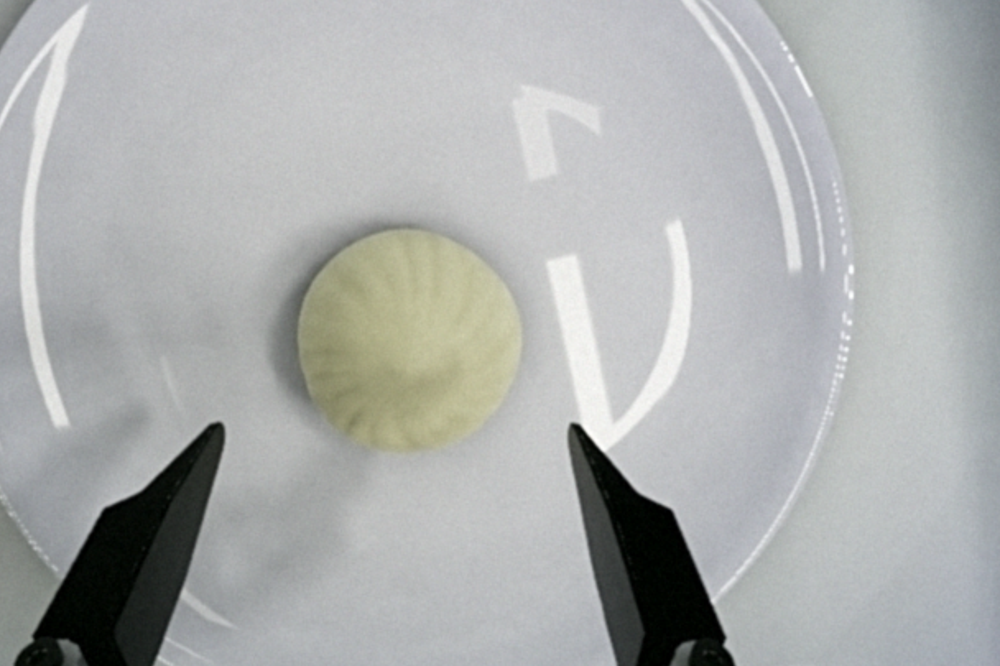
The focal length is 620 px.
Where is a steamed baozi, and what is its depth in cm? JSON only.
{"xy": [435, 326], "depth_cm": 18.6}
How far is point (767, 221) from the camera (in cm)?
21.9
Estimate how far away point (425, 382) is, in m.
0.18
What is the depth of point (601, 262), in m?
0.23
